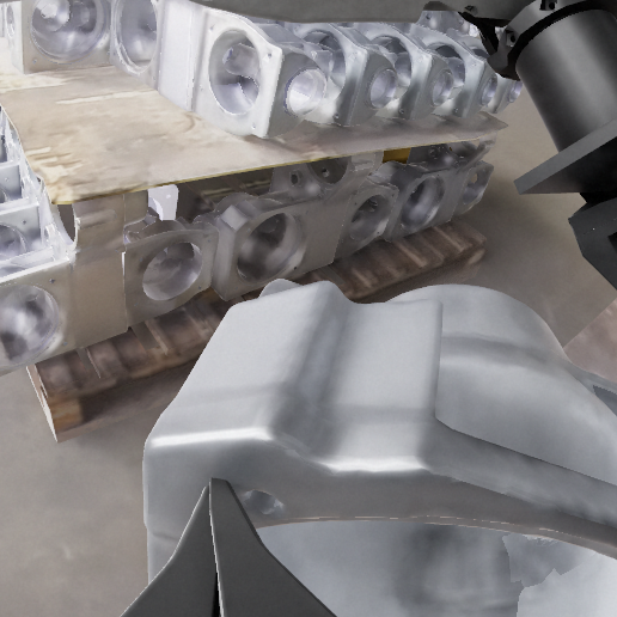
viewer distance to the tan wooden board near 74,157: 22.6 inches
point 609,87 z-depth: 6.7 inches
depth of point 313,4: 8.2 inches
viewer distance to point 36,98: 27.4 inches
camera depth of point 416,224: 51.2 inches
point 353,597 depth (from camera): 8.5 inches
